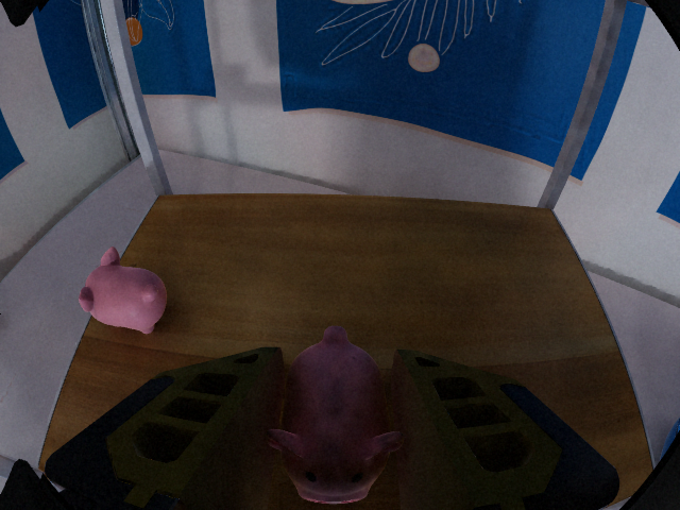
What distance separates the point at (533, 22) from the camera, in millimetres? About 251 millimetres
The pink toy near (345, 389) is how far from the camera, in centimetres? About 8.2 centimetres
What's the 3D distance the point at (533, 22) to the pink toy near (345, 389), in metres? About 0.384 metres
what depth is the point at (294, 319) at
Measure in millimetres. About 150 millimetres
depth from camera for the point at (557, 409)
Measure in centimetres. About 11.5 centimetres
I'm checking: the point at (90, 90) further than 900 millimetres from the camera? No
